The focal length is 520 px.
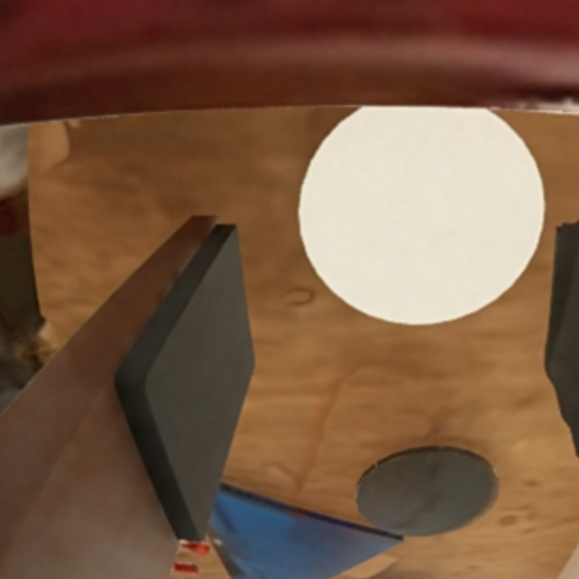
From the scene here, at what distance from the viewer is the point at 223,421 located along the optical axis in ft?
0.22

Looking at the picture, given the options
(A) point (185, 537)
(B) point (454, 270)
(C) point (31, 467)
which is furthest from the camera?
(B) point (454, 270)

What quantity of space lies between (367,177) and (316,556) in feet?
0.36

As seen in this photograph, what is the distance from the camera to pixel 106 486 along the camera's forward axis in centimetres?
4.1

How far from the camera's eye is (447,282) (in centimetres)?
8.6

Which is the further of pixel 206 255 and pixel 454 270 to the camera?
pixel 454 270

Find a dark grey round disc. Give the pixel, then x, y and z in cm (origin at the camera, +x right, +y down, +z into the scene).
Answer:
(408,508), at (2.8, 5.6, 12.1)

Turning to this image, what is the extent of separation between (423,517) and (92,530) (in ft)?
0.35

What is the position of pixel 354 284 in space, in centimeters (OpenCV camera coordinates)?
(1.1, -0.1, 8.9)

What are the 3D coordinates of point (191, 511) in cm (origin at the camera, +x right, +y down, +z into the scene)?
(-1.1, 2.4, 5.3)

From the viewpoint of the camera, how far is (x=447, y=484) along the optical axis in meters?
0.12

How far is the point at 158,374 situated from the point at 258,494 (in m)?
0.09

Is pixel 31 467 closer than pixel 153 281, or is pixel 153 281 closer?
pixel 31 467

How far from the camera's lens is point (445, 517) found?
12.2cm

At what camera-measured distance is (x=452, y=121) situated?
7.3 centimetres

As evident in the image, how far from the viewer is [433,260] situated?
0.09m

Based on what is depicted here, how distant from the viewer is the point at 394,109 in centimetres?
7.4

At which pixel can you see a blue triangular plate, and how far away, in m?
(264, 545), 0.137 m

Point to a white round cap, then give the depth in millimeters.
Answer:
[427, 213], 80 millimeters

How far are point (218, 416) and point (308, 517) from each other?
7.7 centimetres
